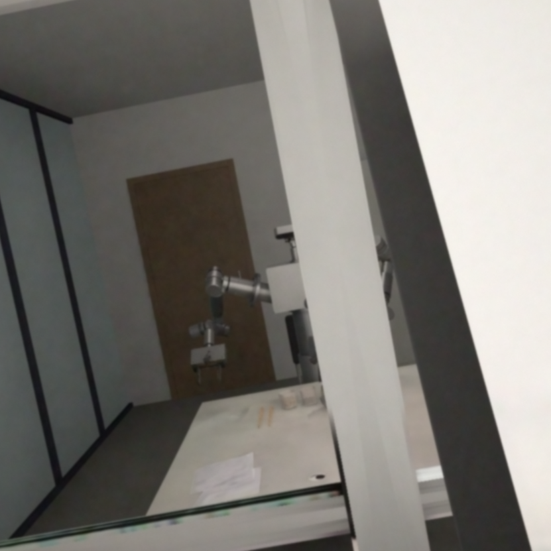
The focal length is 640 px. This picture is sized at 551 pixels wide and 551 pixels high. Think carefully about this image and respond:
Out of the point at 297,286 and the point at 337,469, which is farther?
the point at 297,286

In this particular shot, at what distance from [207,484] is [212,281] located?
1.139m

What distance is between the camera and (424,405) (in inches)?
92.38

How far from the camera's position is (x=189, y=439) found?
247.9cm

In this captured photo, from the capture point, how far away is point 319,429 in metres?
2.306

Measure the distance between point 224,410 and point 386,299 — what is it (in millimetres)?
853

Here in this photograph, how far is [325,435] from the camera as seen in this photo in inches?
88.06

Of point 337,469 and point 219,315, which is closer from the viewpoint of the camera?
point 337,469

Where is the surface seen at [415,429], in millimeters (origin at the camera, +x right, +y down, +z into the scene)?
(462, 511, 2127)

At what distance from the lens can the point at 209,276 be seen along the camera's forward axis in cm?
299.6

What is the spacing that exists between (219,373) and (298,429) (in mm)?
503

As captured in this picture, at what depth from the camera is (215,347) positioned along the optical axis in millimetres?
2799

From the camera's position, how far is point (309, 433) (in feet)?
7.526

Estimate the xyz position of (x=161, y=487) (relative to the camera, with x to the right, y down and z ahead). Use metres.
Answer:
(-0.362, 0.675, 2.066)

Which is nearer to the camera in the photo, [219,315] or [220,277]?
[220,277]

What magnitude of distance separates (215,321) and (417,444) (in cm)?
146.3

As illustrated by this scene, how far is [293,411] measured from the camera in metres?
2.579
